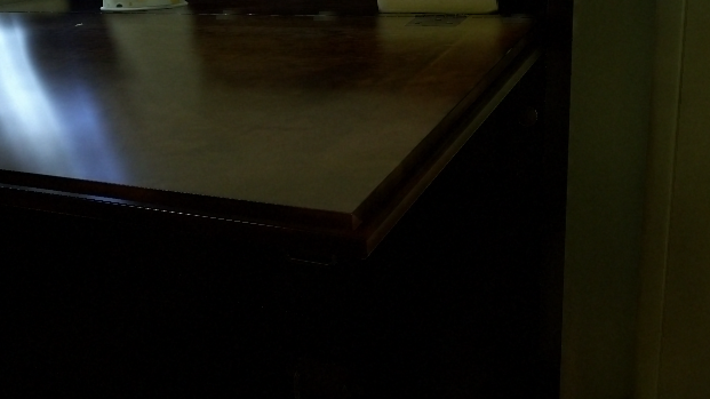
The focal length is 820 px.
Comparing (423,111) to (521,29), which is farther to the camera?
(521,29)

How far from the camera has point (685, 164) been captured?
3.668 ft

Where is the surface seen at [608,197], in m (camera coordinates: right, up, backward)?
(0.266, 0.002, -0.858)

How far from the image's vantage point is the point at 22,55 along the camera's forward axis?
69.1 centimetres

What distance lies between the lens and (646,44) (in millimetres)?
1005

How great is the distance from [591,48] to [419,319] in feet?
0.939

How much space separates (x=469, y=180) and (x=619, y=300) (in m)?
0.417

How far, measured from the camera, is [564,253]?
0.677m

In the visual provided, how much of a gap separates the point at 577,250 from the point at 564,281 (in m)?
0.053

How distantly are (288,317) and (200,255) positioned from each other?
0.114m

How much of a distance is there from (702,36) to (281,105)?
760 mm

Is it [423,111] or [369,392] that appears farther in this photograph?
[369,392]

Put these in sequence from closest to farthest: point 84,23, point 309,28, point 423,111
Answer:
point 423,111
point 309,28
point 84,23

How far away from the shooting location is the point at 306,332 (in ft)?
2.691

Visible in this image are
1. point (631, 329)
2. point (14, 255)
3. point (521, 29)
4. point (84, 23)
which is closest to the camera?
point (521, 29)

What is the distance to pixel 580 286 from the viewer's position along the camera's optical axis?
75.9 cm

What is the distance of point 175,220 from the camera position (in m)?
0.406

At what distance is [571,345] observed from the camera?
2.453 ft

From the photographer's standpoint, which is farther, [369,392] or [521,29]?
[369,392]

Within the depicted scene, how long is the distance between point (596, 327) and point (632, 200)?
235 mm

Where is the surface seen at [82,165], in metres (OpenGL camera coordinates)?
(-0.149, 0.019, -0.451)

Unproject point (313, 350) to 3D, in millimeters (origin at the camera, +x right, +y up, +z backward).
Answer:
(-41, -151, -824)

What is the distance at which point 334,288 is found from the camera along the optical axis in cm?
78.8
